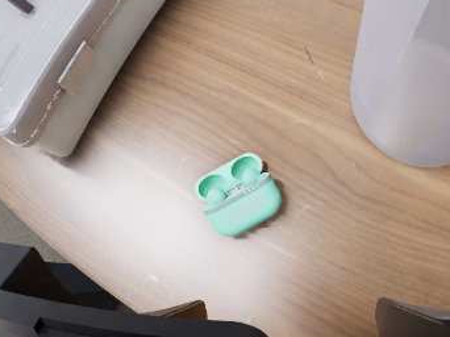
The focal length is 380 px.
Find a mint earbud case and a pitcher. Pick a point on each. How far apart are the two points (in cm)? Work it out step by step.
Mint earbud case: at (238, 206), depth: about 28.4 cm
Pitcher: at (429, 66), depth: about 17.6 cm
Offset across the image: about 13.7 cm
Depth offset = 28.4 - 17.6 = 10.8 cm
Total distance = sqrt(offset across the image^2 + depth offset^2) = sqrt(13.7^2 + 10.8^2) = 17.4 cm
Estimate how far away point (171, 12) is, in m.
0.375
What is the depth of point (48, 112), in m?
0.262
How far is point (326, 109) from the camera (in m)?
0.337
